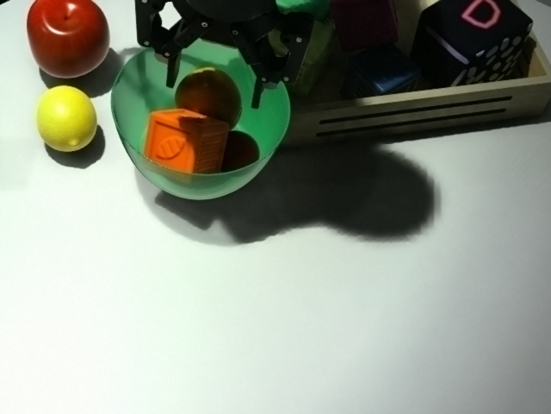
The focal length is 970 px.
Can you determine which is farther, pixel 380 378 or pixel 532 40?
pixel 532 40

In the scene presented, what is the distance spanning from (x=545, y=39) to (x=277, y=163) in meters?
0.342

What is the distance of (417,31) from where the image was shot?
0.936 meters

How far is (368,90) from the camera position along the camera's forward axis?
0.902 meters

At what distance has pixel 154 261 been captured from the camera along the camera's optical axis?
81.9 cm

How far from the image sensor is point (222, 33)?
768 mm

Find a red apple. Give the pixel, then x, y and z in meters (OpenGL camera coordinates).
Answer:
(68,44), at (-0.184, 0.145, -0.857)

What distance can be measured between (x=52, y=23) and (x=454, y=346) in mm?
449

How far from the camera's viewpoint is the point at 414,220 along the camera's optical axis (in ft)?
2.879

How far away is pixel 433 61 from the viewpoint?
0.935 meters

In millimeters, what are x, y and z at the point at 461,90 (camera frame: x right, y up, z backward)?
(173, 109, -903)

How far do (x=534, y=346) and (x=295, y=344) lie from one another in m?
0.204

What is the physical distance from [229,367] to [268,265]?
102mm

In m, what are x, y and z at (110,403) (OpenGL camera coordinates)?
(-0.128, -0.152, -0.745)

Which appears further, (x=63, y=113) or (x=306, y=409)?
(x=63, y=113)

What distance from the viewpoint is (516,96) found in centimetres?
92.9

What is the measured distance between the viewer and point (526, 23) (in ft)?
3.015

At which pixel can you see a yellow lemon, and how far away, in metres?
[67,110], 0.830 metres

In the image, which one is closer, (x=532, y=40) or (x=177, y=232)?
(x=177, y=232)
